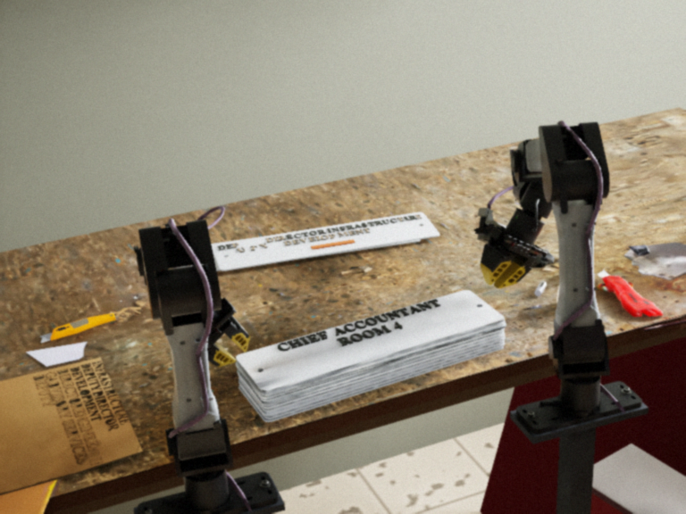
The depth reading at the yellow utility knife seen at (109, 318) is 7.3 feet.
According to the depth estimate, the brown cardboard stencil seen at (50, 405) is 6.5 feet from the camera.
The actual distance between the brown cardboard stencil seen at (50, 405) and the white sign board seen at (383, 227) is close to 2.8 feet.
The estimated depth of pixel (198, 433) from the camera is 5.4 feet.
